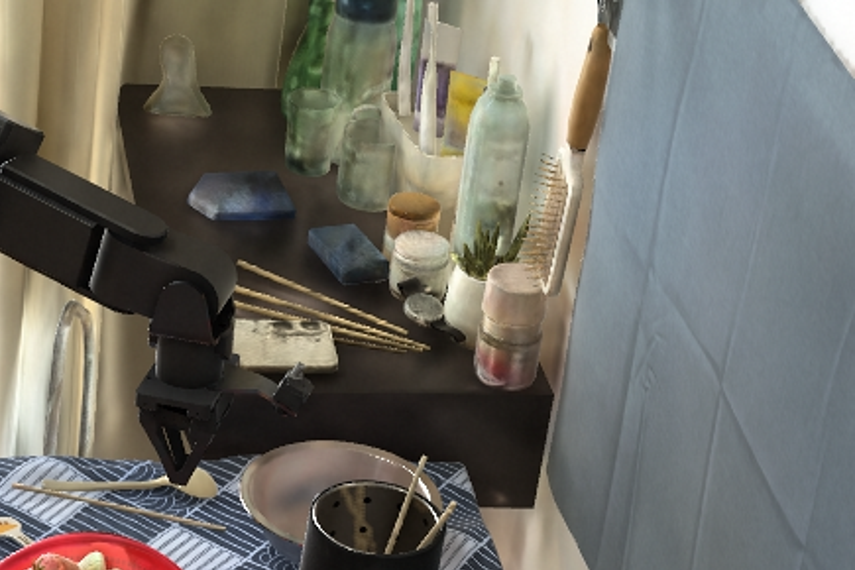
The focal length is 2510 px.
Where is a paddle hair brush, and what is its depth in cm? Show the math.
Pixel: (561, 219)
Opposite edges: (538, 278), (594, 27)
Apparent span = √((594 - 538)² + (278 - 27)²) = 257 px
True span ≈ 24.3 cm
Distance from the camera = focal length × true span / apparent span = 2510 × 24.3 / 257 = 237.3 cm
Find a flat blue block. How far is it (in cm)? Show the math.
Pixel: (230, 199)
Opposite edges: (189, 195), (288, 195)
Apparent span = 288 - 189 = 99 px
True span ≈ 10.3 cm
Distance from the camera = focal length × true span / apparent span = 2510 × 10.3 / 99 = 261.1 cm
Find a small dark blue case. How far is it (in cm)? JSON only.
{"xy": [352, 260], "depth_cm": 248.7}
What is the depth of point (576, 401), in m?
2.258
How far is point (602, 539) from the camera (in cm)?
218.8
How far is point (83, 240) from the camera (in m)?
2.061
